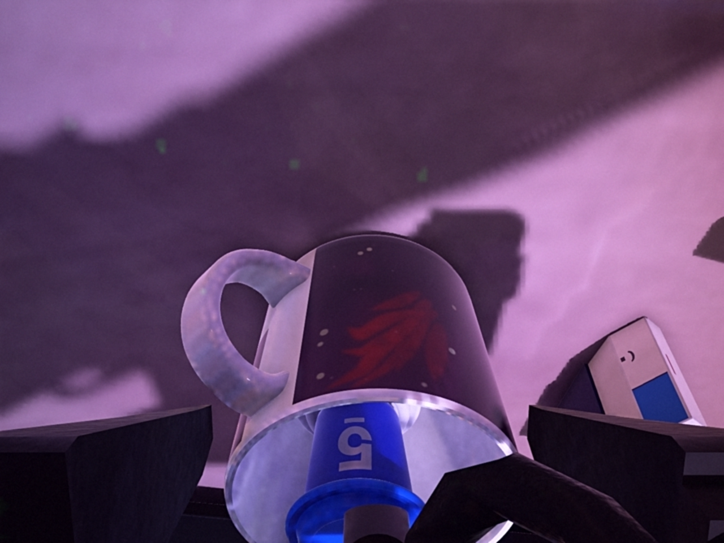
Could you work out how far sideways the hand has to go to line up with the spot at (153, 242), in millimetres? 69 millimetres left
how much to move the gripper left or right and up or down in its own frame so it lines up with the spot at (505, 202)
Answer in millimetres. 42 millimetres right, then 53 millimetres up
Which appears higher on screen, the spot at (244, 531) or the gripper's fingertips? The gripper's fingertips
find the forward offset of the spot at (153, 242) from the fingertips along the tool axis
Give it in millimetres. 45 millimetres
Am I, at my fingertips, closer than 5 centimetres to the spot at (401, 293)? Yes
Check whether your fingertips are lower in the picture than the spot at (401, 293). Yes
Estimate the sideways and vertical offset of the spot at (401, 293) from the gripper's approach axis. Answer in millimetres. 9 millimetres right, then 32 millimetres up
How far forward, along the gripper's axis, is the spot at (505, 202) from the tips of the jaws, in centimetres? 4.0 centimetres
